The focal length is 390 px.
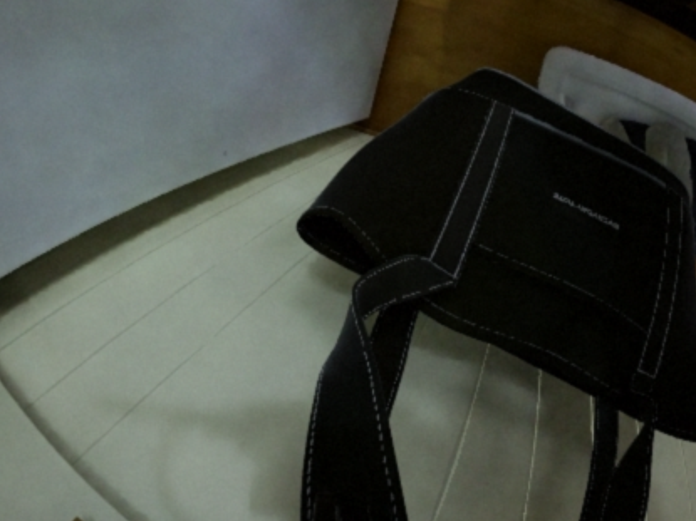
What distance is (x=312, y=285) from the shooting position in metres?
0.482

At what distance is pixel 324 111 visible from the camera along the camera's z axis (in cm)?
81.7

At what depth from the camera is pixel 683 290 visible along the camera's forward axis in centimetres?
31.9

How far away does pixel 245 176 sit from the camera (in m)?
0.710

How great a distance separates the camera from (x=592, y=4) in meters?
0.720

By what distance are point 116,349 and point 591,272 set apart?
1.522ft

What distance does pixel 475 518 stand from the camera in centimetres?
26.5

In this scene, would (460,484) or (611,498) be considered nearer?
(611,498)

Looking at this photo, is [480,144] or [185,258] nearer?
[480,144]

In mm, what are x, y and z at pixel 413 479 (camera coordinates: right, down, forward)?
(56, 184, 290)

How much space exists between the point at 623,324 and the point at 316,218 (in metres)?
0.315

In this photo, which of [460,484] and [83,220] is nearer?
[460,484]

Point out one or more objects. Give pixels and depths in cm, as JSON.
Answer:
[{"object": "black bag", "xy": [547, 185], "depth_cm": 36.5}]

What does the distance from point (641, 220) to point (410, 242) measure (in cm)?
27.7

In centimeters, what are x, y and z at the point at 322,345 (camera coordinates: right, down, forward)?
(-2.6, 8.9, 40.1)

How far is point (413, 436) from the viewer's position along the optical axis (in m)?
0.328

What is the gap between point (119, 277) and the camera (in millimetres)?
412

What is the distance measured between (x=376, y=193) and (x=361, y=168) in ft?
0.165
